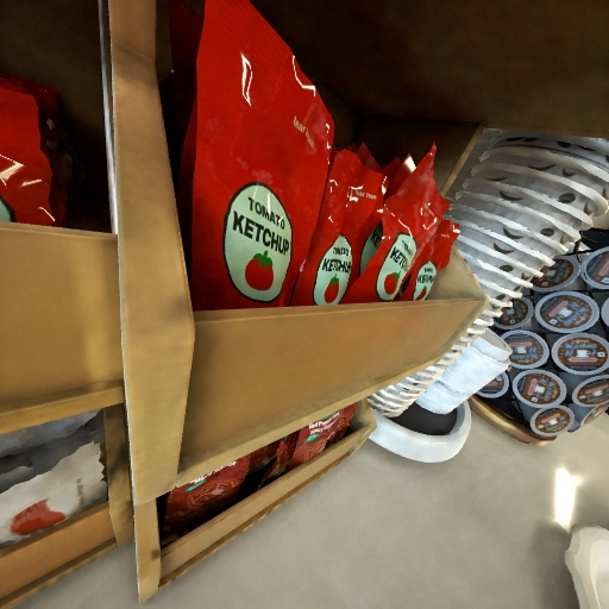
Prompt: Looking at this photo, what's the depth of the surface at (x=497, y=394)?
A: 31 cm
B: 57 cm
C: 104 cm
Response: A

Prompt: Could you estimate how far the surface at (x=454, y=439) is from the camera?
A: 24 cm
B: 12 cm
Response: A

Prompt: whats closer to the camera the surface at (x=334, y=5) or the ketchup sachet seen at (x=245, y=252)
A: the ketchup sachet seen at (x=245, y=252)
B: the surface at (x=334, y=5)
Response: A

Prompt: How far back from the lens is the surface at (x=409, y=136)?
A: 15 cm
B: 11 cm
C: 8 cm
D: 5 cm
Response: A

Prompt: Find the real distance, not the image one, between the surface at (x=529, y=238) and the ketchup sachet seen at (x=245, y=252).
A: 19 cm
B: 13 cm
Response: A

